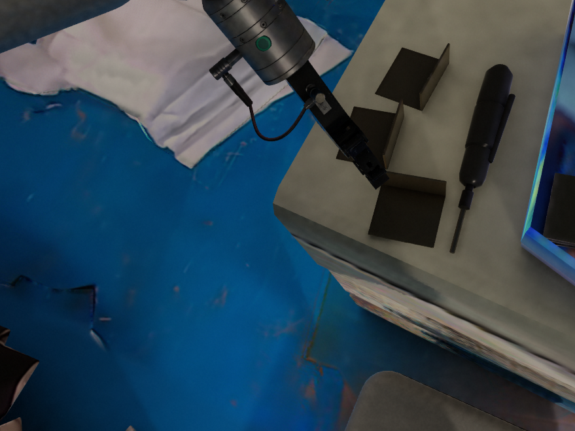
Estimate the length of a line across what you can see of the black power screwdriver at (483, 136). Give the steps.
Physical size ≈ 22.0 cm
Opposite edges: (453, 236), (506, 65)
Size in pixels = √((506 − 453)² + (236 − 65)²) = 179 px
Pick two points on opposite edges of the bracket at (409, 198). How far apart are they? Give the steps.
Physical size ≈ 8.0 cm
Opposite edges: (401, 241), (414, 175)
Size in pixels = √((414 − 401)² + (241 − 175)²) = 67 px
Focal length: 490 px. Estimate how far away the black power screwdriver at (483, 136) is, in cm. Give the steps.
Depth = focal length × physical size ÷ size in pixels = 490 × 22.0 ÷ 179 = 60.2 cm
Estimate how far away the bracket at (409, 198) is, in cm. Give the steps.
Depth = focal length × physical size ÷ size in pixels = 490 × 8.0 ÷ 67 = 58.5 cm
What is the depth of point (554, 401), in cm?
114.2
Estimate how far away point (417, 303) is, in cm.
75.8
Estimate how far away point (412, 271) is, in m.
0.587
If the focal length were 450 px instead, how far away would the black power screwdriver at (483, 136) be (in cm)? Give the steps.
Depth = focal length × physical size ÷ size in pixels = 450 × 22.0 ÷ 179 = 55.3 cm
